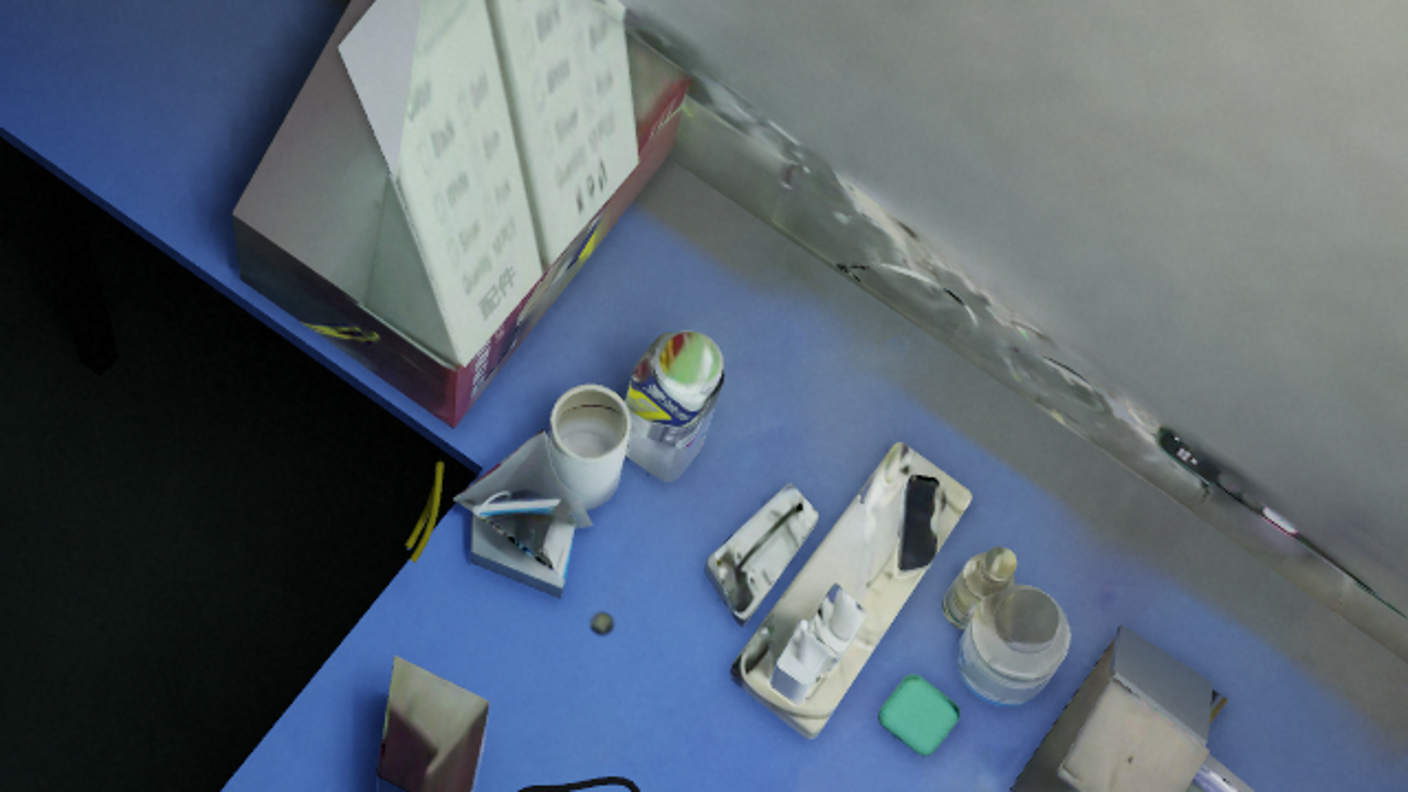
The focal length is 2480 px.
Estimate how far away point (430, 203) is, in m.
1.77
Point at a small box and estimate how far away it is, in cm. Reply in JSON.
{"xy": [416, 727], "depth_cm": 163.2}
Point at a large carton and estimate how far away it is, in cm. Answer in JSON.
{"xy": [456, 216], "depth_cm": 176.6}
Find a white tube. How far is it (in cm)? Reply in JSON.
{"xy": [579, 441], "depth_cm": 181.6}
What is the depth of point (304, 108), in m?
1.79
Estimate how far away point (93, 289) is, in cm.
243.1
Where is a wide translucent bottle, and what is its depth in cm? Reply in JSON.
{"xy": [977, 645], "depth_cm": 173.2}
